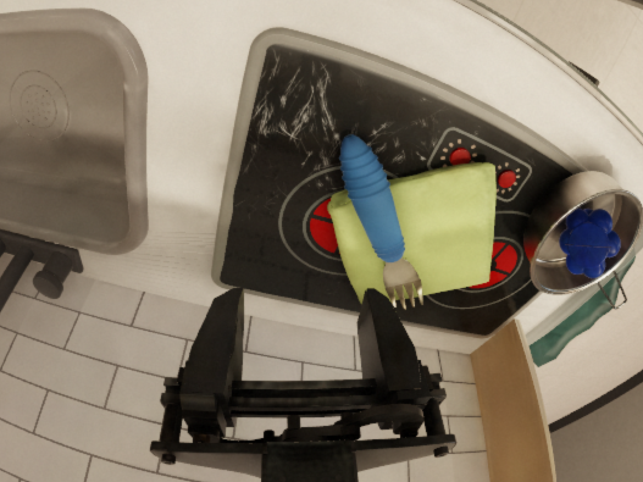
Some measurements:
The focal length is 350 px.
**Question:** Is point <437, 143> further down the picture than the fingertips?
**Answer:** No.

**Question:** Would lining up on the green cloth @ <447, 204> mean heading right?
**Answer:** Yes.

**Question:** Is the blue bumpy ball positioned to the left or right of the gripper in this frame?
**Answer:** right

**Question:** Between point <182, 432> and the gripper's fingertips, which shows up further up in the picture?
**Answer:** The gripper's fingertips.

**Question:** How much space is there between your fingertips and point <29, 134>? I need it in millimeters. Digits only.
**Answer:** 273

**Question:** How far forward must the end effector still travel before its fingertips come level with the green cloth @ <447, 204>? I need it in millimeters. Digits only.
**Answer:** 60

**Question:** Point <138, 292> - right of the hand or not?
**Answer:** No.

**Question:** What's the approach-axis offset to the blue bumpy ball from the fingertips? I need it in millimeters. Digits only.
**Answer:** 33

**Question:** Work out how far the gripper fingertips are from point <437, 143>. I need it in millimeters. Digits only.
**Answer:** 112

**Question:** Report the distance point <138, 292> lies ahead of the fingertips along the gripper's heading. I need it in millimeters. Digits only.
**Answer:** 102

